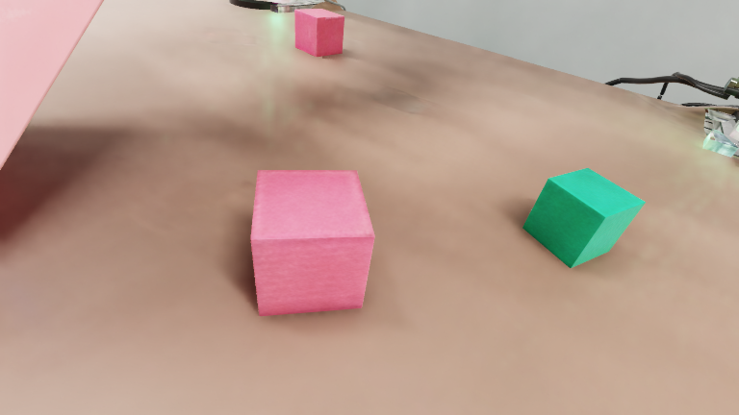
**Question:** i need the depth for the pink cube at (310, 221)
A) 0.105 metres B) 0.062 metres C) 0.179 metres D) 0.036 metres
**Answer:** C)

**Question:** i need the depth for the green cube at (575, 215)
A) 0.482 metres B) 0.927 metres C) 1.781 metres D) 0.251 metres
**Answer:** D)

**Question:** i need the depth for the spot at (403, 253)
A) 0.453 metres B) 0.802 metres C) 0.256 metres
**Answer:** C)

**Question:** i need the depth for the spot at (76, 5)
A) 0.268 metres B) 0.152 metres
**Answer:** B)

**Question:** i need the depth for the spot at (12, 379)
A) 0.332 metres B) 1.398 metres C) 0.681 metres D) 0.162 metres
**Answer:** D)

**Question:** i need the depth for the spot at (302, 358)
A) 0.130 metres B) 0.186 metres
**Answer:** B)

